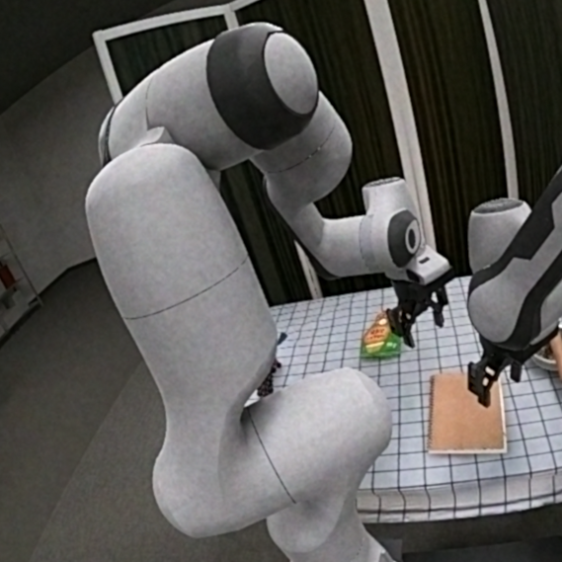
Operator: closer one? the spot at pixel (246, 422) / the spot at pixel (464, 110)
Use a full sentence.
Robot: Checking the spot at pixel (246, 422) against the spot at pixel (464, 110), the one with less depth is the spot at pixel (246, 422).
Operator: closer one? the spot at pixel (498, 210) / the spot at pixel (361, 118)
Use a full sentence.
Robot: Checking the spot at pixel (498, 210) against the spot at pixel (361, 118), the one with less depth is the spot at pixel (498, 210).
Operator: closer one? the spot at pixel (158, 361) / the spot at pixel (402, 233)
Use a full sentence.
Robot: Checking the spot at pixel (158, 361) against the spot at pixel (402, 233), the one with less depth is the spot at pixel (158, 361).
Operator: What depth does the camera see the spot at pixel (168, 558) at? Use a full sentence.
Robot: The spot at pixel (168, 558) has a depth from the camera of 135.3 cm.
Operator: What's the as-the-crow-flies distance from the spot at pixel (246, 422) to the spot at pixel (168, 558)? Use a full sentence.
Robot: The estimated distance from the spot at pixel (168, 558) to the spot at pixel (246, 422) is 147.0 cm.
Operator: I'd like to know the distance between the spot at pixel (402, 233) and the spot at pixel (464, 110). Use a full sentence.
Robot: The spot at pixel (402, 233) and the spot at pixel (464, 110) sit about 101.3 cm from each other.
